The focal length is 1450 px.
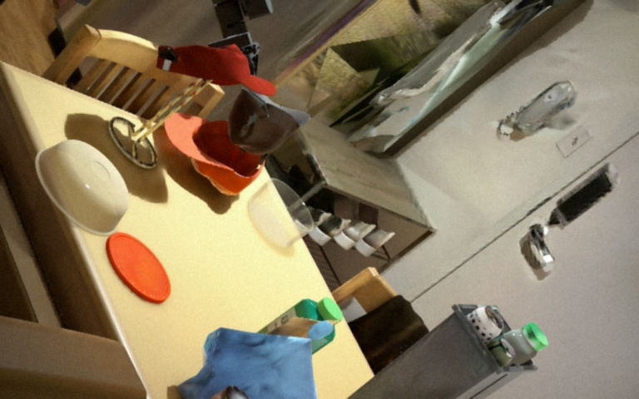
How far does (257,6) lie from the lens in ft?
10.324

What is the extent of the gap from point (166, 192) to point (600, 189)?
1975 millimetres

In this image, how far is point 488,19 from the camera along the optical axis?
448.8 cm

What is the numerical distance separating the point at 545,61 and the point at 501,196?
0.480m

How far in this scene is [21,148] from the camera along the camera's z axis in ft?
8.985

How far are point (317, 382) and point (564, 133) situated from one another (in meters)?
2.039

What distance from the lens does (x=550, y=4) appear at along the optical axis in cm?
456.5

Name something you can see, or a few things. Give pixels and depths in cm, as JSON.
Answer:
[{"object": "clear bowl", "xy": [285, 217], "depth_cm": 322.3}, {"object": "white dome", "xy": [69, 186], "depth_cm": 260.4}, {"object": "red-orange lid", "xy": [152, 273], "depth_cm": 271.0}, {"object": "red cap", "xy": [205, 58], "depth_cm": 283.3}, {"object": "wooden chair", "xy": [123, 48], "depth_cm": 308.7}, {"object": "metal stand", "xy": [154, 163], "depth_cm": 302.4}]

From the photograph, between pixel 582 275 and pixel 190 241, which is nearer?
pixel 190 241

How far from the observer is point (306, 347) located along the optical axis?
258.0 centimetres

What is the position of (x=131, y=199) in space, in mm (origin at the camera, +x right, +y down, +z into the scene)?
(-372, -1, 2857)

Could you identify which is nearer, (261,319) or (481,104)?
(261,319)

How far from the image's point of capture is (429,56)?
15.012 ft

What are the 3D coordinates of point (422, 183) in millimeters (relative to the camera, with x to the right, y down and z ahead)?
(355, -56, 5001)

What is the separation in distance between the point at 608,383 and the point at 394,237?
0.952 meters

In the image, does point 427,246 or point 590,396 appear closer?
point 590,396

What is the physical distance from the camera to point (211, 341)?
2525mm

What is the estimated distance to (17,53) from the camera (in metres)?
4.723
